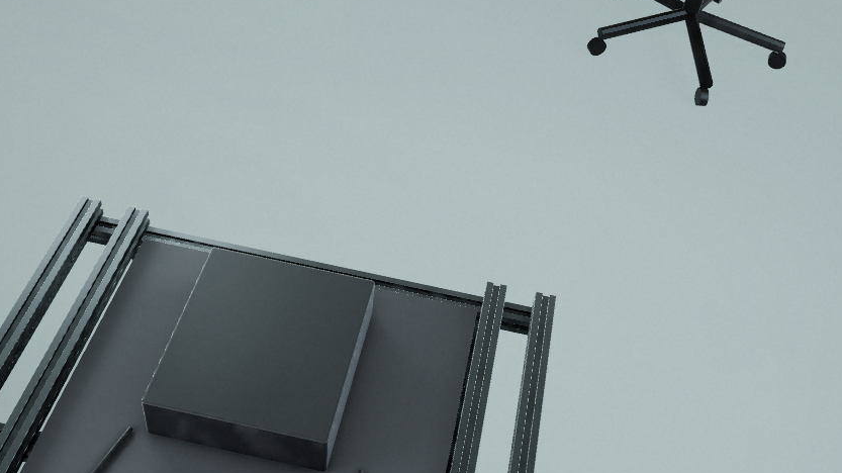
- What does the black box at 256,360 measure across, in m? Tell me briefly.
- Just about 0.24 m.
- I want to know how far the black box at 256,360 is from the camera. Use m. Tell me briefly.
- About 1.24 m from the camera.
